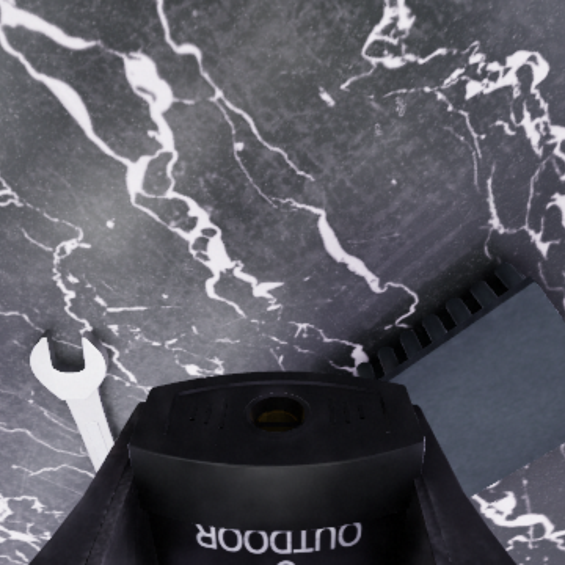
In the photo, the silver wrench at x=87, y=374 is found to the left of the gripper.
The gap between the jaw tips and the black box at x=510, y=341 is about 14.3 cm.
Ignoring sideways offset, the silver wrench at x=87, y=374 is ahead of the fingertips along the gripper's pointing direction by 9.1 cm.
